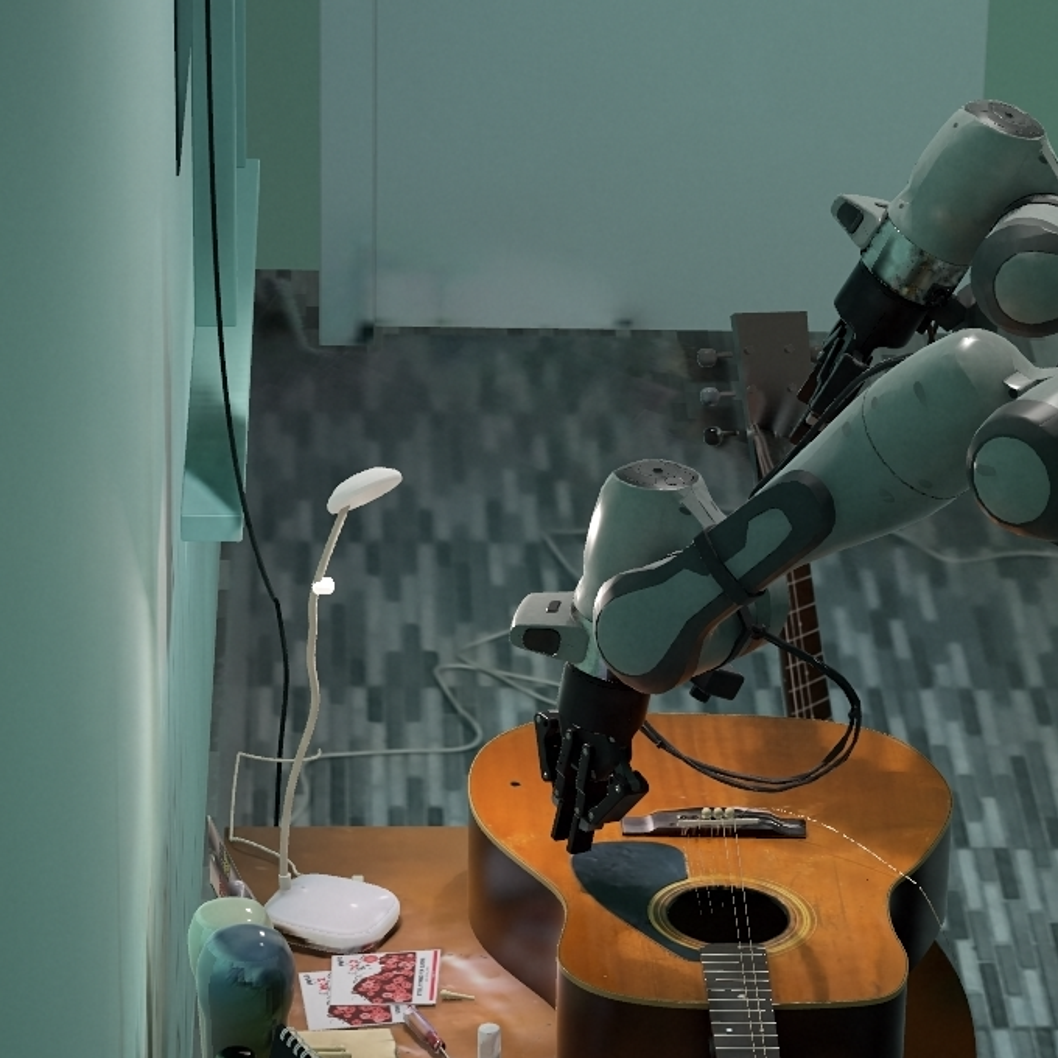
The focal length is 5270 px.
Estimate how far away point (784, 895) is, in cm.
441.9
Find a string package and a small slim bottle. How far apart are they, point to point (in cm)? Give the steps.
String package: pixel (388, 970), depth ~ 449.2 cm
Small slim bottle: pixel (490, 1032), depth ~ 420.8 cm
Gap across the image ~ 10.8 cm
Depth gap = 449.2 - 420.8 = 28.4 cm
Straight-line distance = sqrt(gap across the image**2 + depth gap**2) = sqrt(10.8**2 + 28.4**2) = 30.4 cm
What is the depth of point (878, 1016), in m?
4.283
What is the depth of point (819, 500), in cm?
404.7
